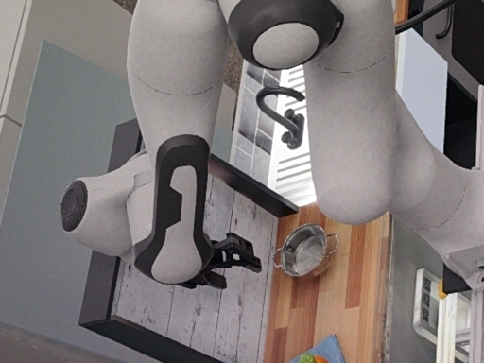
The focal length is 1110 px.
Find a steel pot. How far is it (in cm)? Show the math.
Location: (305, 253)
Opposite edges: (291, 275), (320, 226)
Apparent span = √((320 − 291)² + (275 − 226)²) = 57 px
True span ≈ 9.7 cm
Distance = focal length × true span / apparent span = 1110 × 9.7 / 57 = 188.9 cm
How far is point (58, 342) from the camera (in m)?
2.36
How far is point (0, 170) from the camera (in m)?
2.32
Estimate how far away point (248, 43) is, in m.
1.10
